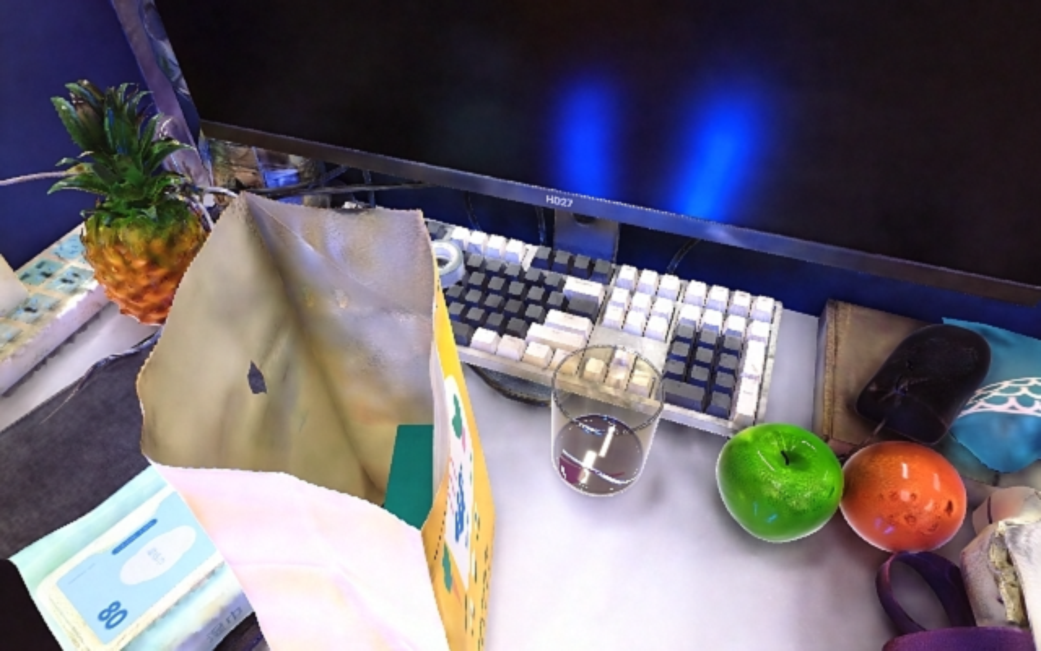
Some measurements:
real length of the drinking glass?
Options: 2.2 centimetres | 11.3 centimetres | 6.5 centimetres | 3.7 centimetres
11.3 centimetres
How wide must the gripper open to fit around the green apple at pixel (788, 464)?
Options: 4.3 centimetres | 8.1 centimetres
8.1 centimetres
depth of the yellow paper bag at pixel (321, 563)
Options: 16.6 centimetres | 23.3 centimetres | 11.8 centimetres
23.3 centimetres
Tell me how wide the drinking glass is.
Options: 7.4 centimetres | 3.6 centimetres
7.4 centimetres
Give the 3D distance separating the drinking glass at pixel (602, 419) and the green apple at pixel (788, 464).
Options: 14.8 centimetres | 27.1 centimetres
14.8 centimetres
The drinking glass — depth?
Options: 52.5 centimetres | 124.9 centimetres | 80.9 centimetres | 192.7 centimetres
52.5 centimetres
